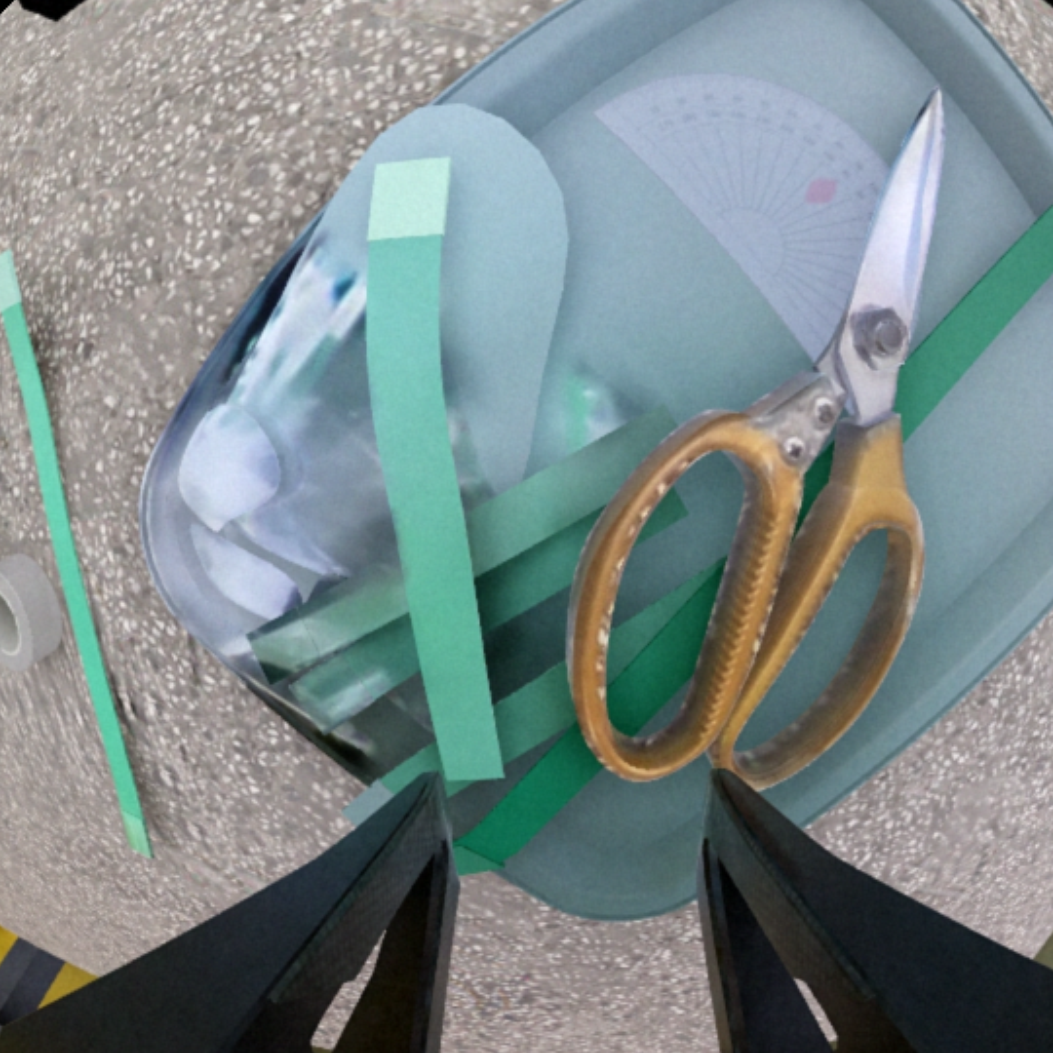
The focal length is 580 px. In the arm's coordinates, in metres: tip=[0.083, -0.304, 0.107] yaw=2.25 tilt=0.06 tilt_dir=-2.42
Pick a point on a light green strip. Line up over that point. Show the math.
Light green strip: pixel (16, 322)
Where the gripper would land: (572, 691)
Gap right in the picture ≈ -0.178 m
Gap up in the picture ≈ 0.113 m
Picture right, in the arm's axes = (cos(yaw), sin(yaw)) = (cos(2.25), sin(2.25)) = (-0.628, 0.778)
Picture up, in the arm's axes = (-sin(yaw), cos(yaw)) = (-0.778, -0.628)
Move = gap right × picture right + gap up × picture up = -0.178 × (-0.628, 0.778) + 0.113 × (-0.778, -0.628) = (0.024, -0.209) m
New position = tip + move = (0.083, -0.304) + (0.024, -0.209) = (0.107, -0.513) m
Length of the move = √(0.024² + (-0.209)²) = 0.210 m
Lined up before moving (within 0.02 m)? 0.210 ≥ 0.02, so no
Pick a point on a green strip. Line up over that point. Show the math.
Green strip: pixel (447, 638)
Where the gripper would land: (572, 691)
Gap right in the picture ≈ -0.029 m
Gap up in the picture ≈ 0.012 m
Picture right, in the arm's axes = (cos(yaw), sin(yaw)) = (cos(2.25), sin(2.25)) = (-0.628, 0.778)
Picture up, in the arm's axes = (-sin(yaw), cos(yaw)) = (-0.778, -0.628)
Move = gap right × picture right + gap up × picture up = -0.029 × (-0.628, 0.778) + 0.012 × (-0.778, -0.628) = (0.009, -0.030) m
New position = tip + move = (0.083, -0.304) + (0.009, -0.030) = (0.092, -0.334) m
Length of the move = √(0.009² + (-0.030)²) = 0.031 m
Lined up before moving (within 0.02 m)? 0.031 ≥ 0.02, so no
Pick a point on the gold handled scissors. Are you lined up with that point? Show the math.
Gold handled scissors: pixel (872, 478)
Where the gripper would land: (572, 691)
Gap right in the picture ≈ 0.071 m
Gap up in the picture ≈ 0.050 m
Picture right, in the arm's axes = (cos(yaw), sin(yaw)) = (cos(2.25), sin(2.25)) = (-0.628, 0.778)
Picture up, in the arm's axes = (-sin(yaw), cos(yaw)) = (-0.778, -0.628)
Move = gap right × picture right + gap up × picture up = 0.071 × (-0.628, 0.778) + 0.050 × (-0.778, -0.628) = (-0.083, 0.024) m
New position = tip + move = (0.083, -0.304) + (-0.083, 0.024) = (0.000, -0.280) m
Length of the move = √((-0.083)² + 0.024²) = 0.086 m
Lined up (within 0.02 m)? 0.086 ≥ 0.02, so no
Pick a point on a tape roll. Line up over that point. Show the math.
Tape roll: pixel (28, 628)
Where the gripper would land: (572, 691)
Gap right in the picture ≈ -0.192 m
Gap up in the picture ≈ 0.010 m
Picture right, in the arm's axes = (cos(yaw), sin(yaw)) = (cos(2.25), sin(2.25)) = (-0.628, 0.778)
Picture up, in the arm's axes = (-sin(yaw), cos(yaw)) = (-0.778, -0.628)
Move = gap right × picture right + gap up × picture up = -0.192 × (-0.628, 0.778) + 0.010 × (-0.778, -0.628) = (0.113, -0.156) m
New position = tip + move = (0.083, -0.304) + (0.113, -0.156) = (0.196, -0.460) m
Length of the move = √(0.113² + (-0.156)²) = 0.193 m
Lined up before moving (within 0.02 m)? 0.193 ≥ 0.02, so no
